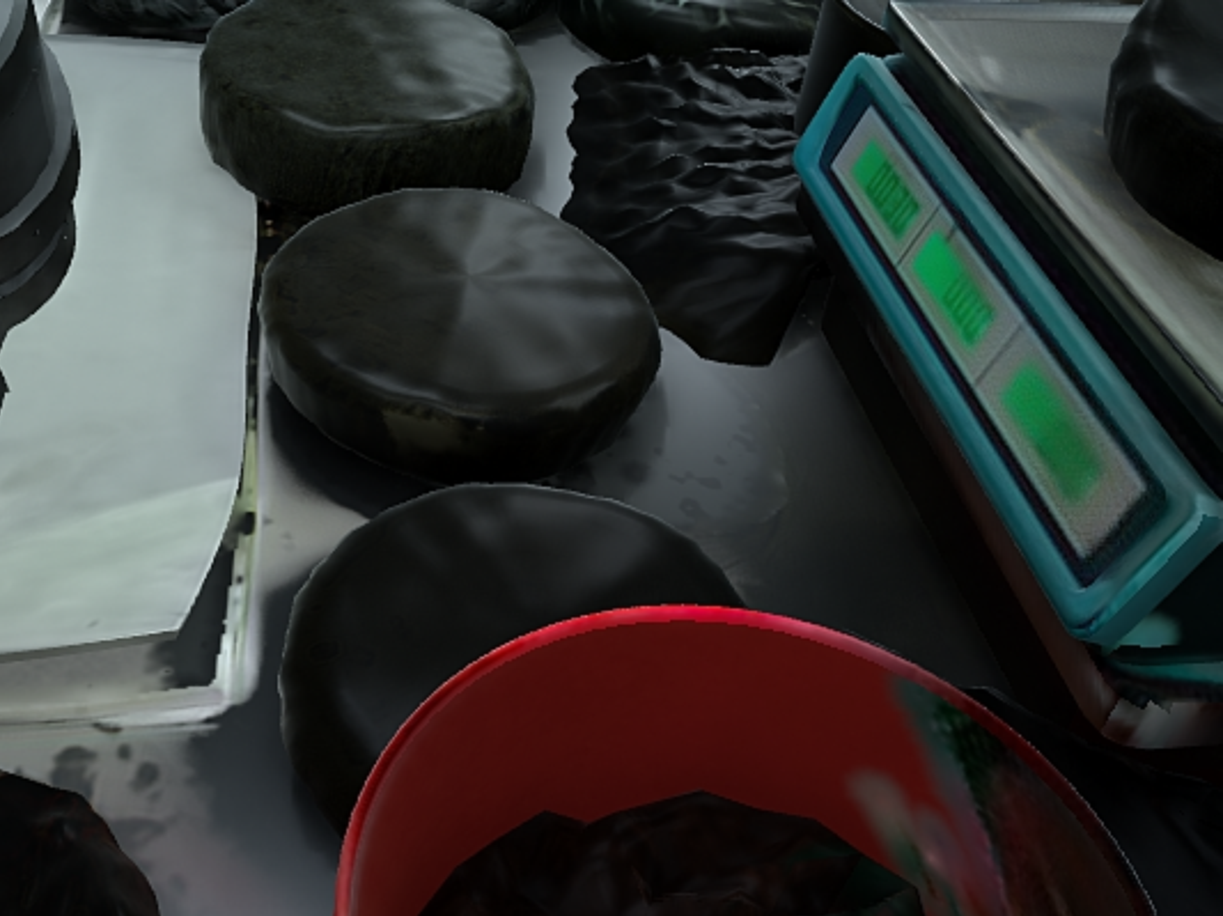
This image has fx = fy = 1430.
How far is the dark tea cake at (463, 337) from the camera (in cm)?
65.6
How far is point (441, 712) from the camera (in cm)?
30.8
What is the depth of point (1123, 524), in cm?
47.4
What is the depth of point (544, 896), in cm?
34.6
